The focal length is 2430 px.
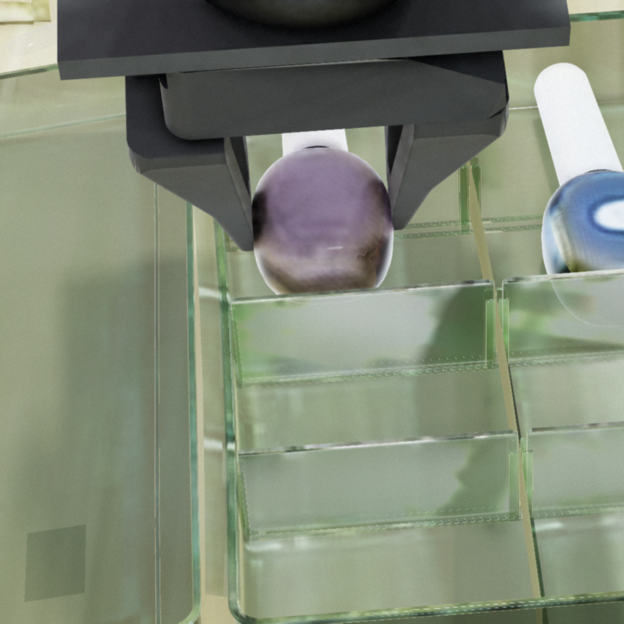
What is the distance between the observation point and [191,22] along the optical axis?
486 mm

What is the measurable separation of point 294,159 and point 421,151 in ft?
0.237

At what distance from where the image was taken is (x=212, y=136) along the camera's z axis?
50.4 centimetres

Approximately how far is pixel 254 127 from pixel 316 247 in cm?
6.4

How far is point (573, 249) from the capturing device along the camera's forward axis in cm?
57.9

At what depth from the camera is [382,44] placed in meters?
0.484

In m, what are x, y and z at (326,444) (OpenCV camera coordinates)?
(0.003, 0.029, 0.527)

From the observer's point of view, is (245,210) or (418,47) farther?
(245,210)

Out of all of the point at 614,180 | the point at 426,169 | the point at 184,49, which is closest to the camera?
the point at 184,49

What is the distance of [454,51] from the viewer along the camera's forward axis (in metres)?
0.487

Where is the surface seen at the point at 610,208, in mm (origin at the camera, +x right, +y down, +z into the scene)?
(72, -25, 587)

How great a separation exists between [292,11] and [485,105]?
0.159 feet

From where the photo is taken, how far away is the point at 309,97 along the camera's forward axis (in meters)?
0.500

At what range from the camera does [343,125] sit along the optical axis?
504mm

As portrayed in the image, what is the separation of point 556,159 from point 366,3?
0.473 feet

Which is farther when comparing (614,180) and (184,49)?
(614,180)

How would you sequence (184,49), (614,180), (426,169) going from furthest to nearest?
(614,180) → (426,169) → (184,49)

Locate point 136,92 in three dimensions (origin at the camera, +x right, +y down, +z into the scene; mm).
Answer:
(-37, -46, 515)

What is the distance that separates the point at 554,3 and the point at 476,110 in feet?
0.099

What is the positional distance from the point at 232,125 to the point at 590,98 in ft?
0.503

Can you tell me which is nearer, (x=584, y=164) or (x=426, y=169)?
(x=426, y=169)

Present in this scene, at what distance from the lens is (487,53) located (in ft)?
1.648

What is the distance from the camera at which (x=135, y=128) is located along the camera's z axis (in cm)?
50.9
